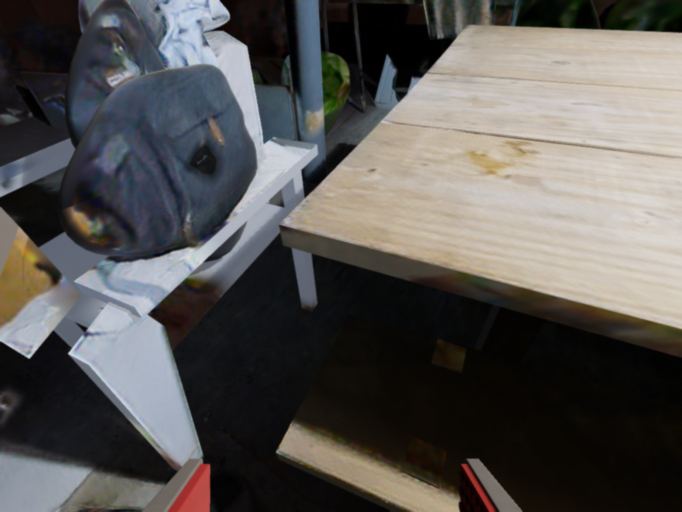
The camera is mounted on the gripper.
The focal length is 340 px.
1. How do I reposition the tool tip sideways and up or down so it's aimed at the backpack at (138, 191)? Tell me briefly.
251 mm left and 167 mm up.
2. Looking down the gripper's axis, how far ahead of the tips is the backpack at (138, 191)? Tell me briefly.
288 mm forward.
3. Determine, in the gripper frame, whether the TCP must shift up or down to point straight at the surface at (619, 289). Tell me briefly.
You'd move up.
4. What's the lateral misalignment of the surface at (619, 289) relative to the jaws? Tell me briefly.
It's 207 mm right.
